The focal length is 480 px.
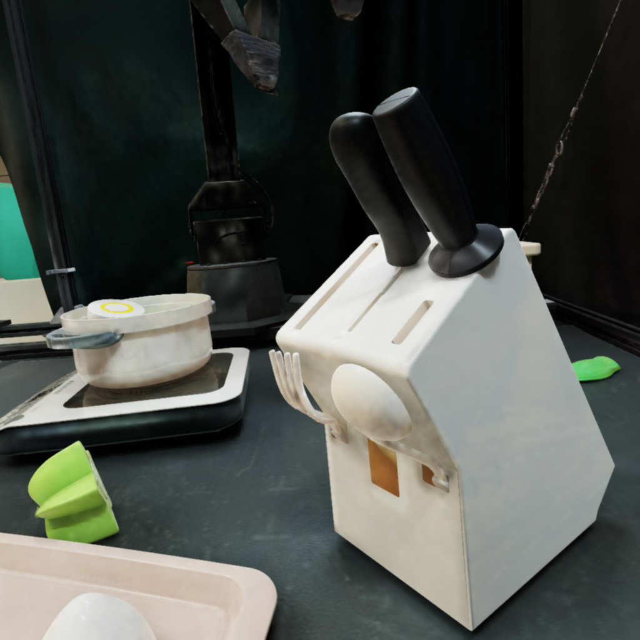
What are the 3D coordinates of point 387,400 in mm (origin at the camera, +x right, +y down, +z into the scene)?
(19, 23, 134)

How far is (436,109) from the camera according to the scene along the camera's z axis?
735mm

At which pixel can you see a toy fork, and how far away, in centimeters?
(290, 379), 17.8 centimeters

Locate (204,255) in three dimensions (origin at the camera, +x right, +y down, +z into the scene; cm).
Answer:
(-15.3, -8.5, 63.4)

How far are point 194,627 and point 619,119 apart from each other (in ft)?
1.845

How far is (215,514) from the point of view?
25.3 cm

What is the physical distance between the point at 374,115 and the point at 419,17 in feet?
2.338

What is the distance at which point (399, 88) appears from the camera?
2.398ft

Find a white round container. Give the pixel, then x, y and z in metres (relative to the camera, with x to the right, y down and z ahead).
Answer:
[170,344], at (-0.112, 0.018, 0.358)

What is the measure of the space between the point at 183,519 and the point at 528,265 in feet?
0.678

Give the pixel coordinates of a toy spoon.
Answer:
[371,409]

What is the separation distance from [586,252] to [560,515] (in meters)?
0.467

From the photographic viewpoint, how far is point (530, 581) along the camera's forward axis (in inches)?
7.42

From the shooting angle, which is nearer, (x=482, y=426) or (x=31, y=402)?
(x=482, y=426)

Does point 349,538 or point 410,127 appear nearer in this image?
point 410,127

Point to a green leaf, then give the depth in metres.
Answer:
(605, 367), 0.399 metres

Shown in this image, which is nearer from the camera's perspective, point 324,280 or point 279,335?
point 279,335

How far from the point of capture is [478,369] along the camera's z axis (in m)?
0.151

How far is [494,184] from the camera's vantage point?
0.760 metres

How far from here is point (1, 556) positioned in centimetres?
22.0

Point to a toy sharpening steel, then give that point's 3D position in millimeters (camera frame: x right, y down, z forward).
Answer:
[427,190], at (30, -37, 135)

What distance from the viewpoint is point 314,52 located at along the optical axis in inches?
30.11
